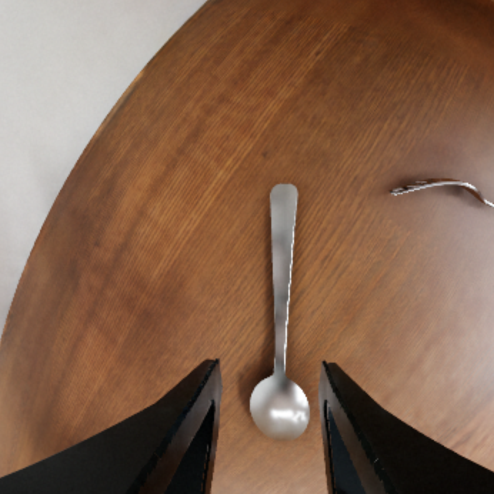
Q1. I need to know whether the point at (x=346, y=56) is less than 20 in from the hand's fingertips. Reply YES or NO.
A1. YES

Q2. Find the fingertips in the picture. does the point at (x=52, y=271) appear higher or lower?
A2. higher

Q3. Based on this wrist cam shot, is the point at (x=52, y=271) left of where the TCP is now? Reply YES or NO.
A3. YES

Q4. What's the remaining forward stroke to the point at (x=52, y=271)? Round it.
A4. approximately 13 cm

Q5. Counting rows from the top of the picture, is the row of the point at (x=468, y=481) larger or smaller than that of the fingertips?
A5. larger

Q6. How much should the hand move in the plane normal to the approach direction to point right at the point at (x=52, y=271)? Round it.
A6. 21 cm to the left, 3 cm down

